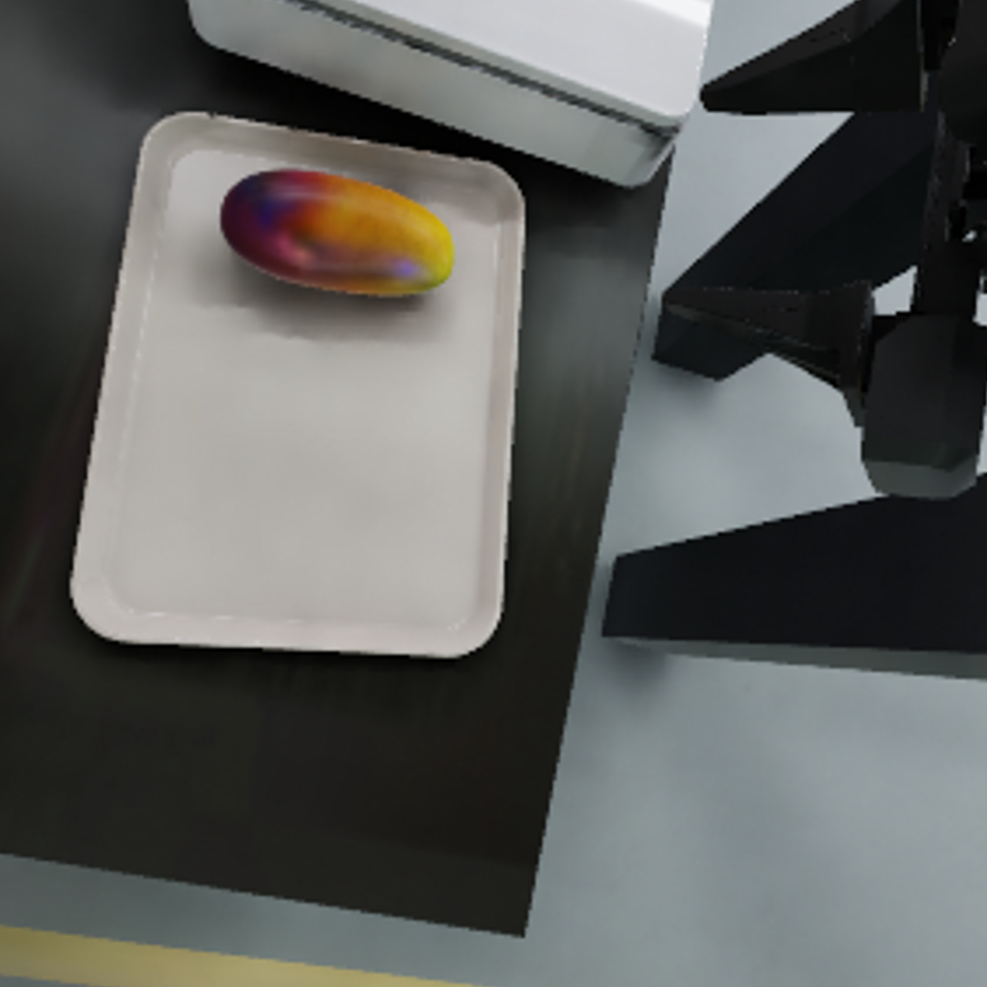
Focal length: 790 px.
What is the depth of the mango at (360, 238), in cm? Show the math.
Actual size ≈ 13.0 cm
Endpoints: (221, 210), (454, 257)
Size in the image = √((454 - 221)² + (257 - 210)²) = 238 px
Depth = focal length × actual size / size in the image = 790 × 13.0 / 238 = 43.2 cm
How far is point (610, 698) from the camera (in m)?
1.313
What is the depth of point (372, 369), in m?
0.483
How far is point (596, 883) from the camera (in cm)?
125.5
